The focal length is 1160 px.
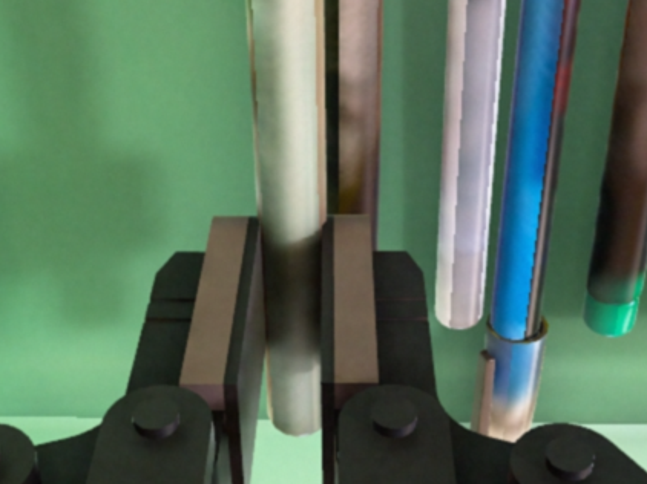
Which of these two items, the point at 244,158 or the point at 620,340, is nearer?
the point at 244,158

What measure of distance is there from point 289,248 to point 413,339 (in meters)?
0.023

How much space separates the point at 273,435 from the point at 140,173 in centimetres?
6.2

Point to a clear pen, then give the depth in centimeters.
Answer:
(468, 183), 18.8 centimeters

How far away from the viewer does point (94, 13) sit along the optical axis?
0.599 feet

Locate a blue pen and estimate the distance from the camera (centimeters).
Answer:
(526,195), 18.8 centimeters

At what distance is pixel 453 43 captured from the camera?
0.576 ft

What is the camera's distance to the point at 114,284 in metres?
0.214

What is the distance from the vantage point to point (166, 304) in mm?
151

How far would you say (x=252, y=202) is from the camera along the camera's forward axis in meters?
0.202

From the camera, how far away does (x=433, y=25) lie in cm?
18.2

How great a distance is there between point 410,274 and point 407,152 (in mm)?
45

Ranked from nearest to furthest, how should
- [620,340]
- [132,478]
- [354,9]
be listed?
[132,478] → [354,9] → [620,340]

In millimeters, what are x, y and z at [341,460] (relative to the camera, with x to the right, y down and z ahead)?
(2, 23, 121)

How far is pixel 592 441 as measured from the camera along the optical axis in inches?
4.83

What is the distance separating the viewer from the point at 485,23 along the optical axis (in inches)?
6.76

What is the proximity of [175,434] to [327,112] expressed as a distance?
7.3 centimetres

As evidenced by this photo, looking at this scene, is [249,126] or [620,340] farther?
[620,340]

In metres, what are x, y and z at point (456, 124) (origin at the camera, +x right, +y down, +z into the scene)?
(0.021, -0.019, 0.183)
